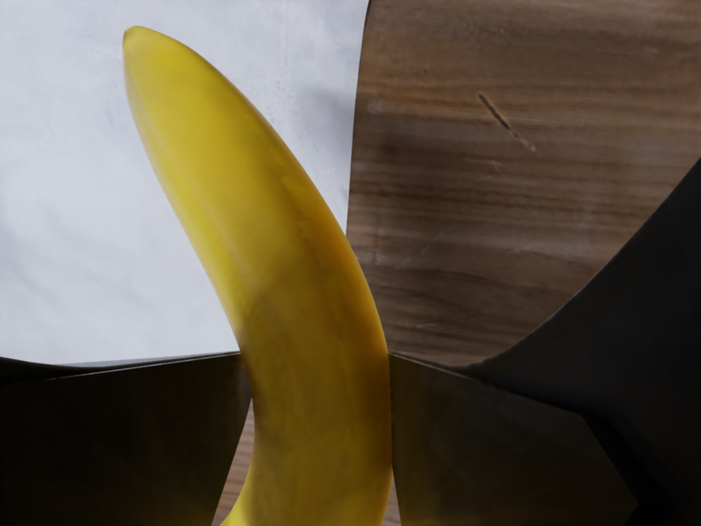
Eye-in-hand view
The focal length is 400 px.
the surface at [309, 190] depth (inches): 3
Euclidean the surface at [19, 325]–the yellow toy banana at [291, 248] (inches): 8
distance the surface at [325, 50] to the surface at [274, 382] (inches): 6
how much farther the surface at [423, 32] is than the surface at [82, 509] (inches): 6
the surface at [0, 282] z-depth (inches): 8
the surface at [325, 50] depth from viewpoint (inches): 7
